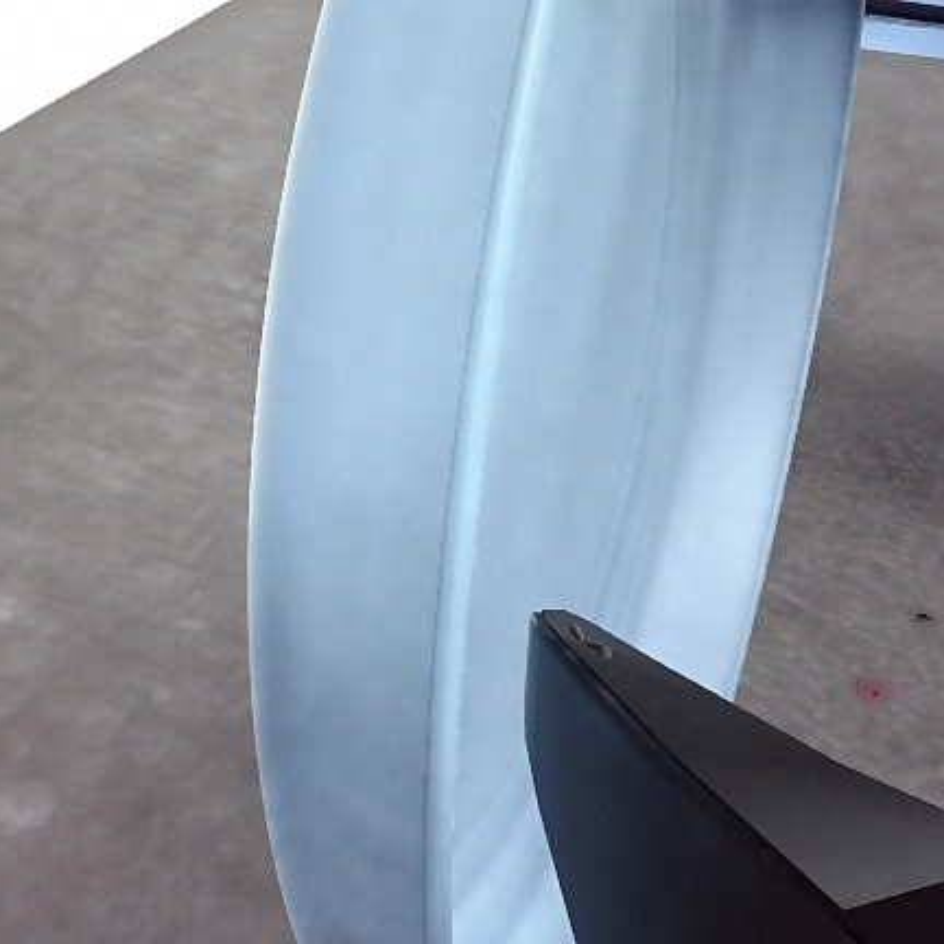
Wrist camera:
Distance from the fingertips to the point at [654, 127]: 0.138 metres.
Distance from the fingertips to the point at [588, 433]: 0.114 metres.
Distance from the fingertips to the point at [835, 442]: 0.427 metres.
